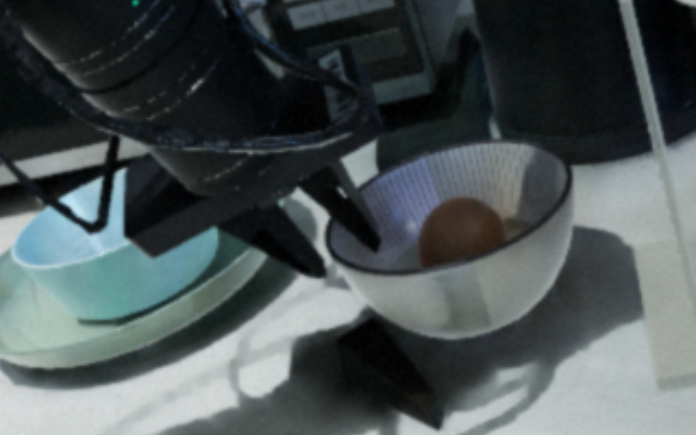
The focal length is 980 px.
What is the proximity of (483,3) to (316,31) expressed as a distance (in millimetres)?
136

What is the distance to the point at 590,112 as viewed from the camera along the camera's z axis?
21.50 inches

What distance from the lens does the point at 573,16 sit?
0.524 meters

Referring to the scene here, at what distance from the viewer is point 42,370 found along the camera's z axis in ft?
1.860

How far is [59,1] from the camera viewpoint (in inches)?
12.56

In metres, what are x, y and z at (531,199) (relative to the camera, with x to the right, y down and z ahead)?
(0.091, -0.009, 0.478)

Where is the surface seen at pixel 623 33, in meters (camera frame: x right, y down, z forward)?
(0.150, -0.100, 0.524)

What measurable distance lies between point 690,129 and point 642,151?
31 millimetres

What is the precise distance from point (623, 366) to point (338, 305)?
168mm

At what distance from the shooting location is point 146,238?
0.406 m

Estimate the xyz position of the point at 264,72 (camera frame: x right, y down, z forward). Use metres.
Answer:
(-0.032, -0.056, 0.381)

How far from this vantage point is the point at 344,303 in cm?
52.3

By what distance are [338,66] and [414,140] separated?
273mm

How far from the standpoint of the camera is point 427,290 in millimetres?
405

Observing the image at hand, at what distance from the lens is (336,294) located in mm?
534

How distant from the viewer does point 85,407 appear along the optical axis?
518mm
